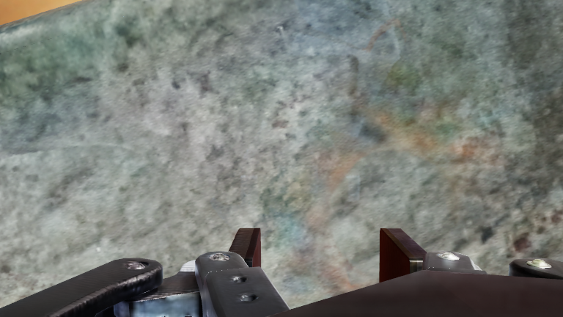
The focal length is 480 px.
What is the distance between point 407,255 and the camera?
12.6cm

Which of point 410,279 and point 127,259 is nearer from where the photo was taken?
point 410,279

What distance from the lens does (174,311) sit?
4.21 inches

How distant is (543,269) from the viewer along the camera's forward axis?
0.104m

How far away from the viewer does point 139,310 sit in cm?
10.4

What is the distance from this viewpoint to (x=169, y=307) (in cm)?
10.7

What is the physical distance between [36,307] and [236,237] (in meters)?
0.066

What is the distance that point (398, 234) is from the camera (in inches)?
5.84

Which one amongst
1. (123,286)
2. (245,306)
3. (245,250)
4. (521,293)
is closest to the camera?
(521,293)

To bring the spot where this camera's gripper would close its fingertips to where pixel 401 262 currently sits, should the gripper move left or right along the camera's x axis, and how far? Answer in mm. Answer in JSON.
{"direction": "right", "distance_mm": 20}

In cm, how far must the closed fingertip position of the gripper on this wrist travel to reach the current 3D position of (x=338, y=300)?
13.6

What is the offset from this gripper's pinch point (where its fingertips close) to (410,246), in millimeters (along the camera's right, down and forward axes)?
(24, -8, -27)

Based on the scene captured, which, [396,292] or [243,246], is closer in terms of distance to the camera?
[396,292]

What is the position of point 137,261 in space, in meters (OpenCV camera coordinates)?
(-0.033, 0.024, 0.112)

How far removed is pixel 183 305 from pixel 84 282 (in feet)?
0.072

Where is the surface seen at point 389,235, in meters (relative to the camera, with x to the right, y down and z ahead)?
(0.033, 0.023, 0.146)

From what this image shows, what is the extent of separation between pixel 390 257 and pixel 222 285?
0.243 ft

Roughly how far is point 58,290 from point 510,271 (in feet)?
0.316

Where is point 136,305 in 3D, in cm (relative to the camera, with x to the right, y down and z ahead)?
(-3.1, 3.2, 10.4)

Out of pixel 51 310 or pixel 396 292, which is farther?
pixel 51 310

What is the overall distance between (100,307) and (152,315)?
15 mm

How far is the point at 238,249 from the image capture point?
0.132m

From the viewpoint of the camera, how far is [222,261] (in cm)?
11.1

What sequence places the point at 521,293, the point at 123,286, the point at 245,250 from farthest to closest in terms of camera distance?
1. the point at 245,250
2. the point at 123,286
3. the point at 521,293

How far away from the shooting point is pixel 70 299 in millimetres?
88
